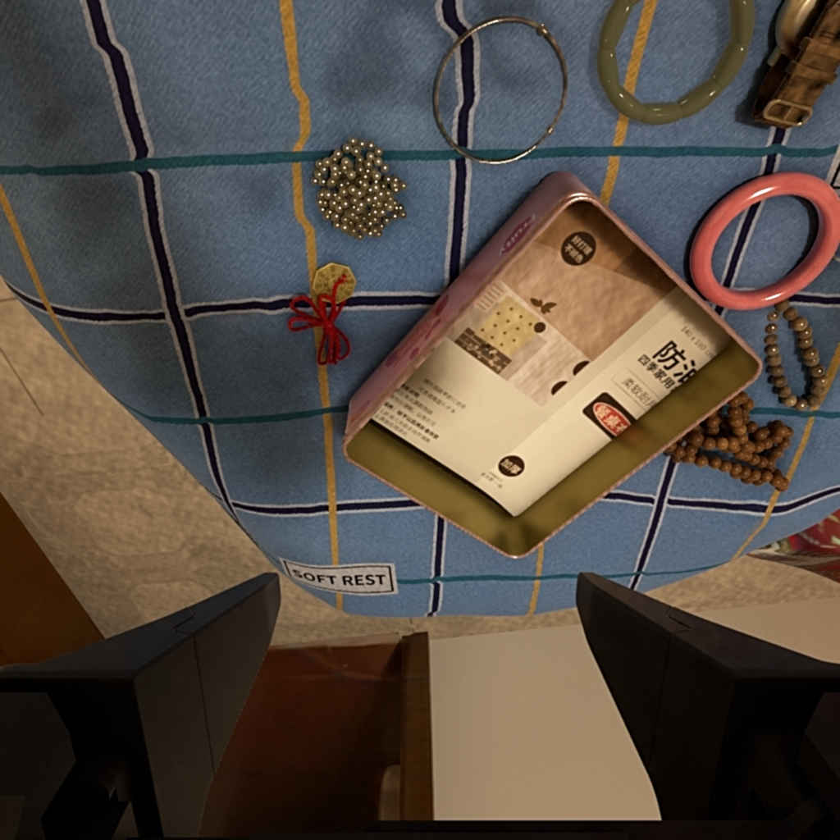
Operator: Determine the displacement, expressed in the gripper frame, that brings the fingertips to the green jade bracelet at (619,12). Give it in millimeters. Answer in a sentence.
Robot: Relative to the gripper's fingertips, the green jade bracelet at (619,12) is positioned 84 millimetres to the right, 182 millimetres up and 155 millimetres forward.
Operator: How far must I translate sideways so my jaws align with the bead chain, in millimeters? Answer in a sentence.
Robot: Measured sideways from the fingers, the position of the bead chain is 24 millimetres to the left.
Operator: Current distance from fingertips to the red cord coin pendant, in millimeters? Reply in plain English.
Robot: Straight-line range from the fingertips to the red cord coin pendant: 215 millimetres.
Operator: Given the wrist camera frame, should the end effector be moved up or down to point directly at the bead chain? Answer in a sentence.
Robot: To point right at the bead chain, the image-frame shift for the gripper is up.
Operator: What's the forward offset of the brown wooden bead string at (737,425) from the fingertips along the tool axis, in millimeters? Answer in a sentence.
Robot: In the gripper's forward direction, the gap from the tips to the brown wooden bead string at (737,425) measures 212 millimetres.
